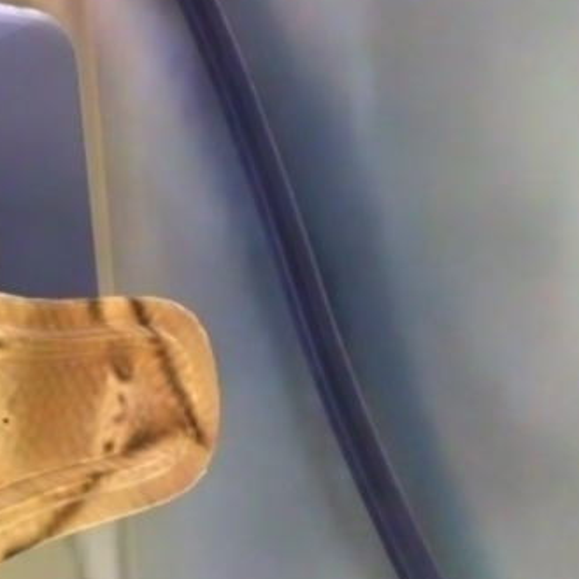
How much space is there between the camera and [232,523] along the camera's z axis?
0.275 metres

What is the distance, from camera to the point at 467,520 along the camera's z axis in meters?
0.240

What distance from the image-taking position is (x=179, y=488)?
0.217 metres

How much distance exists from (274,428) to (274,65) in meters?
0.071

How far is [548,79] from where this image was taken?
228 mm

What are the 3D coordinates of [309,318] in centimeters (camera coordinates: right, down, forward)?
(0.4, 0.5, 24.6)

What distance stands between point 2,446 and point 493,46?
107mm

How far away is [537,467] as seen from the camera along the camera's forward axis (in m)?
0.231

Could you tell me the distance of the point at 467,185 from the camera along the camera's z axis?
238 millimetres

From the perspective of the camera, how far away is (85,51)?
0.293m

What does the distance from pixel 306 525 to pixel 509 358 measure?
5.7 centimetres

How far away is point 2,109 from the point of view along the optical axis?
263 mm

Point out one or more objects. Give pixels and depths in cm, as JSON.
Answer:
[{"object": "cable", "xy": [262, 178], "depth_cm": 25.2}]

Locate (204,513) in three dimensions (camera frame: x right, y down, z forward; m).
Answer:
(-0.017, 0.046, 0.280)

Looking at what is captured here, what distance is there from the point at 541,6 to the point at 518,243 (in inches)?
1.59
